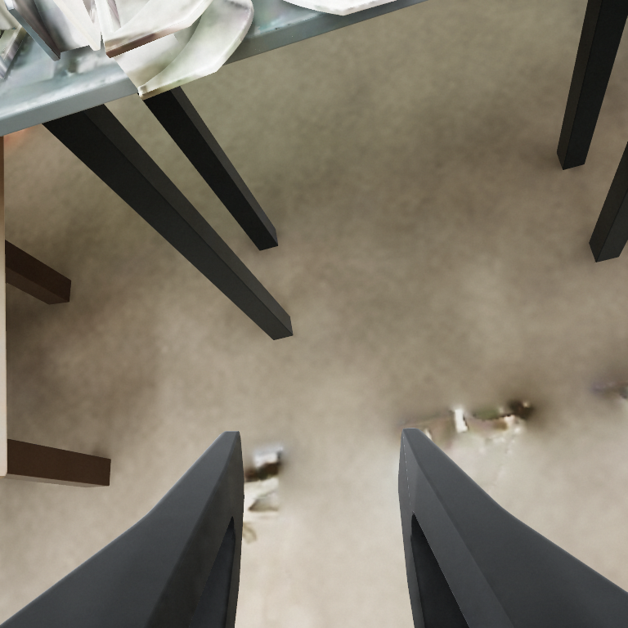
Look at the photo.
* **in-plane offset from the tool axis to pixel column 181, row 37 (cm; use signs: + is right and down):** (-5.3, -4.8)
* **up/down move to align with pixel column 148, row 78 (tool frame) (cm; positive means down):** -3.3
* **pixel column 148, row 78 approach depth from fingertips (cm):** 18.9
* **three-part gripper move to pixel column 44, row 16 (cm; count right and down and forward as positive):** (-11.4, -5.4, +21.5)
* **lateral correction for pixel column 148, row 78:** left
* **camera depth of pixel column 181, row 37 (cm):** 26.1
